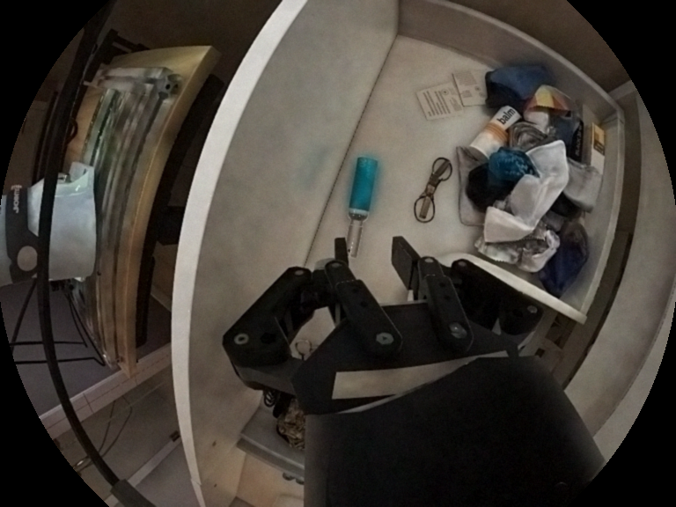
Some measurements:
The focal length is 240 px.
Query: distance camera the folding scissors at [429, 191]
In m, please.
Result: 0.245 m
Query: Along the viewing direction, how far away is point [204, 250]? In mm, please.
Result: 107 mm
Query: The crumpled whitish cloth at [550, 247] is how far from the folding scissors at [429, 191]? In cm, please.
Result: 15.0 cm
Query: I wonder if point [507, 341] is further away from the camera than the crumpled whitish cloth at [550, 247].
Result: no
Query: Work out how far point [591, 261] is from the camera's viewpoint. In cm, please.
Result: 15.7 cm
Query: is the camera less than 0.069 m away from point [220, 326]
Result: no
